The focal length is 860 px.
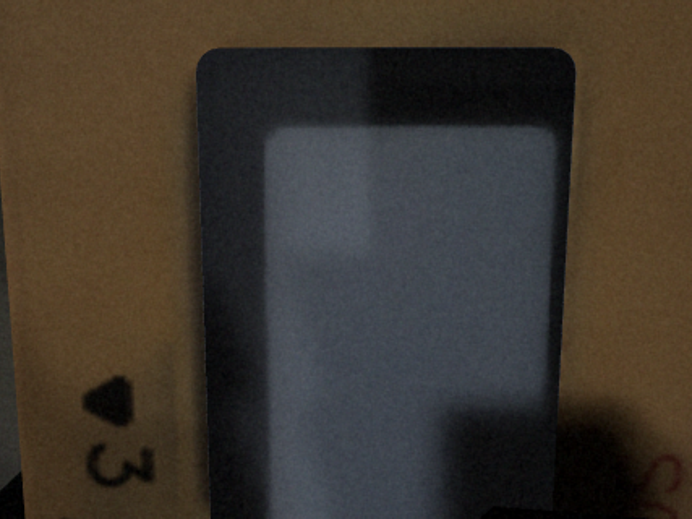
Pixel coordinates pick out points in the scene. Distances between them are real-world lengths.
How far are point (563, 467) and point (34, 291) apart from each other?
73mm

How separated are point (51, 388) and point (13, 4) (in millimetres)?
48

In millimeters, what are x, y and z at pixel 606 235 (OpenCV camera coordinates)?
(33, -3, 110)

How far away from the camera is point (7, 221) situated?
4.16 inches

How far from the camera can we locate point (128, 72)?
0.103 metres

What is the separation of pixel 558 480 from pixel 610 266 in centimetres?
3.0

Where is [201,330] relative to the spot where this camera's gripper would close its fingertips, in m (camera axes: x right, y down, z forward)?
(-0.021, -0.025, -0.031)

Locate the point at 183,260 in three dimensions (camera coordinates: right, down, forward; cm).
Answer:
(-2.1, 0.0, 10.8)

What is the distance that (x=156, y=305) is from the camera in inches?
4.29

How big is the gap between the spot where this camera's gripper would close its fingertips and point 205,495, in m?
0.035

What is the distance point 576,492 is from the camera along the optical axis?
4.57 inches

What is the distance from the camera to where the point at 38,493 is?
112 millimetres

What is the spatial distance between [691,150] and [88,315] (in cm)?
7.8

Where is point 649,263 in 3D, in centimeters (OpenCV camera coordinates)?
(3.9, 0.1, 11.0)

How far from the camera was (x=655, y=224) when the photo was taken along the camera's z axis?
4.31 inches

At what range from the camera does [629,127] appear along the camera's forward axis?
0.107 meters

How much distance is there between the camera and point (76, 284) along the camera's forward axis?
108mm

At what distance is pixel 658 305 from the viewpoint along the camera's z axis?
11.1 cm

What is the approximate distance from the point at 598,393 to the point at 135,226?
64 mm

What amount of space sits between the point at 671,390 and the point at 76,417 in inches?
3.07

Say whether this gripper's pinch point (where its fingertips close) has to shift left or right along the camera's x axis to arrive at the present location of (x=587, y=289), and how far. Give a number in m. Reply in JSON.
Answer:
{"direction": "right", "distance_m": 0.028}
